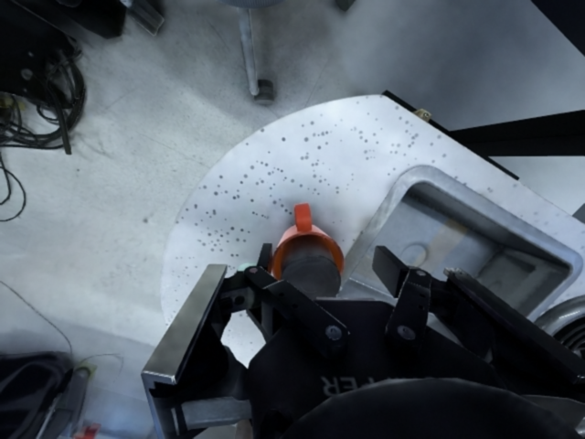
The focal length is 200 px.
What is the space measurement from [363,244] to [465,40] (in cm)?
85.9

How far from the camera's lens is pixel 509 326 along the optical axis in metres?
0.078

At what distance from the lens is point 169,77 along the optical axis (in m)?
0.618

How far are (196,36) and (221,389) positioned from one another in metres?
0.838

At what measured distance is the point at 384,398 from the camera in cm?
3.5

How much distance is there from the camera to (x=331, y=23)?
23.38 inches

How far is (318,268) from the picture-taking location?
5.30 inches

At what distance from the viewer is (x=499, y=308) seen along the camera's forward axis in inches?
3.35

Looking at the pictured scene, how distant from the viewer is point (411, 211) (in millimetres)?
262

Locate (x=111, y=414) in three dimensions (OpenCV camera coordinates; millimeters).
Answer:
(-982, 1057, 1080)

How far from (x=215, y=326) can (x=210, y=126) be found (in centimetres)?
72.2

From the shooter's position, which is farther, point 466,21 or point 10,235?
point 10,235

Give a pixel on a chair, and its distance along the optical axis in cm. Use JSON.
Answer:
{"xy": [258, 90], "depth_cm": 57.2}

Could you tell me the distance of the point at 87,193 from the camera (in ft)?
2.349

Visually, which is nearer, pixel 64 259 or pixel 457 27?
pixel 457 27

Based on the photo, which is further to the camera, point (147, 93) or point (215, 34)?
point (147, 93)

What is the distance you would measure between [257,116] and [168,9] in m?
0.361

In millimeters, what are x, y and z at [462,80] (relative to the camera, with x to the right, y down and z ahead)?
(561, -455, 656)
